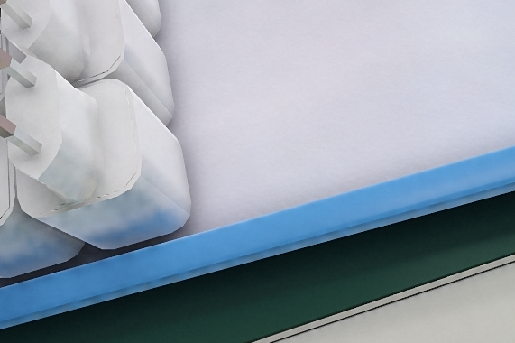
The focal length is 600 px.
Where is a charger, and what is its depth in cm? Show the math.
Location: (124, 161)
Edges: (67, 233), (109, 79)
Apparent span = √((109 − 67)² + (233 − 79)²) = 160 px
True span ≈ 4.5 cm
Distance from the camera = focal length × true span ÷ apparent span = 600 × 4.5 ÷ 160 = 16.9 cm
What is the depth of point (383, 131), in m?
0.19
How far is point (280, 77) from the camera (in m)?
0.20
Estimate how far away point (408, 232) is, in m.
0.18
